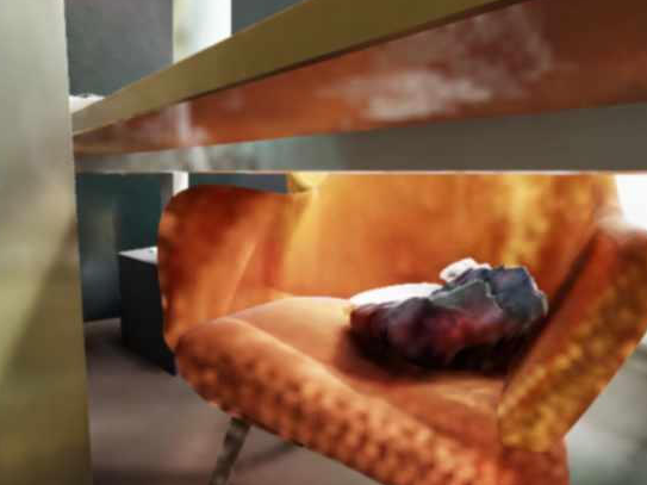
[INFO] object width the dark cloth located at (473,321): 0.125 m
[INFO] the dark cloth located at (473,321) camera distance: 0.531 m
